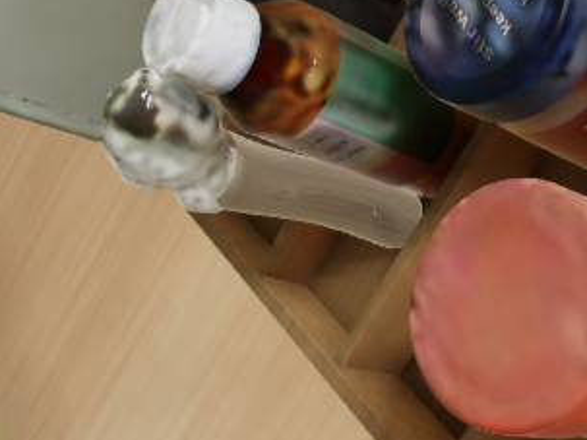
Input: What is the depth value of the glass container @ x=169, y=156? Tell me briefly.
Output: Somewhere near 286 mm.
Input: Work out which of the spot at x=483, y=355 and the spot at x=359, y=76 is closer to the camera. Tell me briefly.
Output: the spot at x=483, y=355
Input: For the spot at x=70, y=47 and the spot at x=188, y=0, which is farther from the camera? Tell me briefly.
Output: The spot at x=70, y=47.
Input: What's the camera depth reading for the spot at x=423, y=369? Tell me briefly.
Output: About 225 mm from the camera.
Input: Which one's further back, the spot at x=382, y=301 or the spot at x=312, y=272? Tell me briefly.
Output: The spot at x=312, y=272, it's more distant.
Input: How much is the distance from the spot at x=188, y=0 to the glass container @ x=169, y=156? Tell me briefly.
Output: I get 45 mm.
